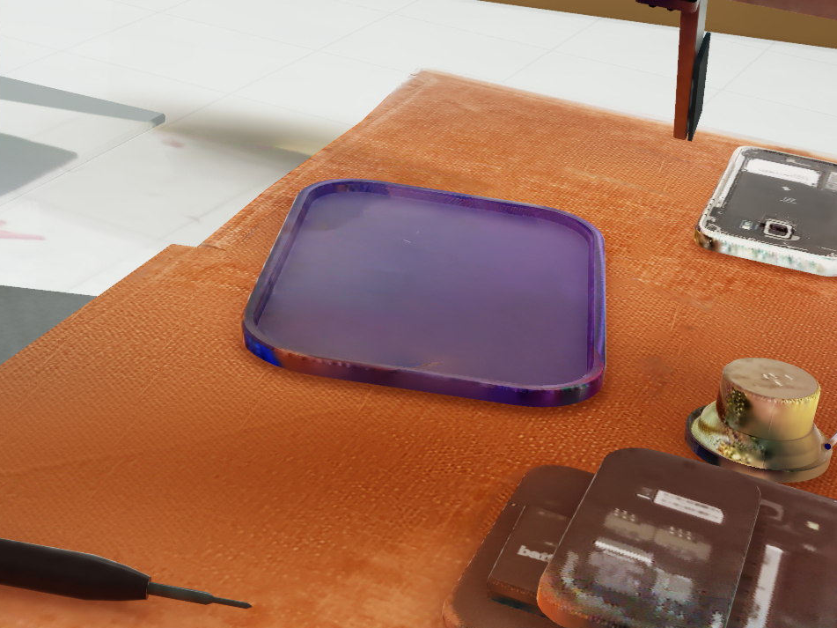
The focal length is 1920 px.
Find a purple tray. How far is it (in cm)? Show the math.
Pixel: (388, 299)
Edges: (263, 265), (605, 316)
Size in the image = √((605 - 263)² + (316 - 265)²) = 346 px
True size ≈ 14.3 cm
Distance from the camera = focal length × true size / size in the image = 1920 × 14.3 / 346 = 79.4 cm
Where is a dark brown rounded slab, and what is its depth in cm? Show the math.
Pixel: (682, 513)
Edges: (566, 528), (740, 576)
Size in the image = √((740 - 566)² + (576 - 528)²) = 180 px
True size ≈ 5.4 cm
Distance from the camera = focal length × true size / size in the image = 1920 × 5.4 / 180 = 57.6 cm
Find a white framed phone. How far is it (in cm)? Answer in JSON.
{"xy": [751, 215], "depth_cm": 91.0}
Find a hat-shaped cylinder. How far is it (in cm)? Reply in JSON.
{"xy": [745, 421], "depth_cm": 68.9}
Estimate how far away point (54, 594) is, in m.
0.575
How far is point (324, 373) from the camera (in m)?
0.725
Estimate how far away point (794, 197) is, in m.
0.939
